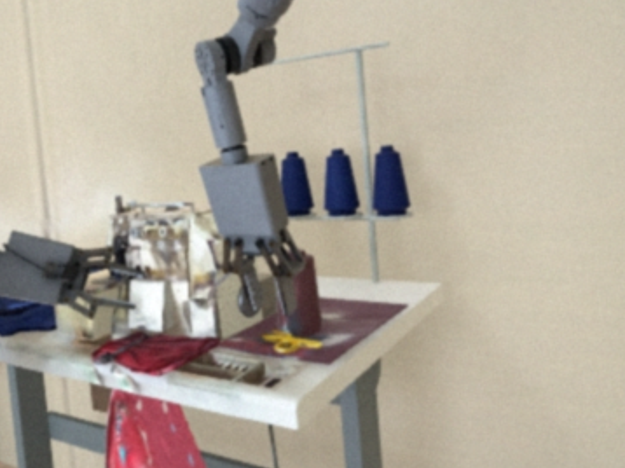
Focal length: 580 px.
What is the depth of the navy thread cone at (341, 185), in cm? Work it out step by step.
Actual size ≈ 13.8 cm
Edge pixels: (341, 148), (341, 216)
Size in pixels = 216 - 148 = 68 px
Depth = focal length · actual size / size in pixels = 580 · 13.8 / 68 = 117.7 cm
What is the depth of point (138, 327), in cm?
95.6
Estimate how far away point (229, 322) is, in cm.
93.1
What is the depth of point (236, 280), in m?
0.950
